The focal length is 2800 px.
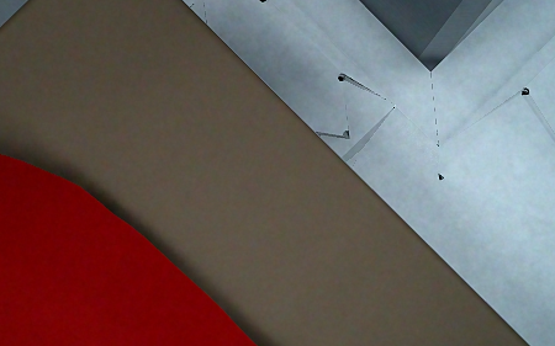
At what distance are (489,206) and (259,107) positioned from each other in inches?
11.84

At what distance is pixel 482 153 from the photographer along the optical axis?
1.499 meters

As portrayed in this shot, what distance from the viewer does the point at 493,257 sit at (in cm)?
149.2

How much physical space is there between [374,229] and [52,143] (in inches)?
5.71

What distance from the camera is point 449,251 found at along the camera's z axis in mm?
1490

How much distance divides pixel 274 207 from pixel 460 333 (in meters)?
0.098

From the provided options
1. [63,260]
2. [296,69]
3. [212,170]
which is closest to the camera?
[63,260]

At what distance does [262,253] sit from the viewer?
3.988 feet

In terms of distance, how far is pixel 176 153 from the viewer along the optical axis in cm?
121.8

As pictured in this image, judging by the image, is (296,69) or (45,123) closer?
(45,123)

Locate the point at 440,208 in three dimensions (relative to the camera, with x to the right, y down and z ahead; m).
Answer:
(0.087, 0.019, 1.493)

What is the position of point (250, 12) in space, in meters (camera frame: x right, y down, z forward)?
(-0.014, -0.086, 1.499)

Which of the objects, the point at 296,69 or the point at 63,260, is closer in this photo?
the point at 63,260

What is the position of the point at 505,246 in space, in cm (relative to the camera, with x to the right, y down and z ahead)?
(12.1, 3.9, 149.3)

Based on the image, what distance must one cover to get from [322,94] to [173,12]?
28.0cm

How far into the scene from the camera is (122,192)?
121.4 centimetres

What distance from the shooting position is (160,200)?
47.83 inches

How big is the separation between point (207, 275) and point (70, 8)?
132 mm

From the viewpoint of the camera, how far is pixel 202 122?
1221mm

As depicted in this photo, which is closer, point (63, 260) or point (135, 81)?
point (63, 260)

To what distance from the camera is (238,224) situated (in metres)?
1.216

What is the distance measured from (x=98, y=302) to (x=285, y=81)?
37.6 centimetres

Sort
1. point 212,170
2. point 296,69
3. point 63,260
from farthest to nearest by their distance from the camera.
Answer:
point 296,69, point 212,170, point 63,260
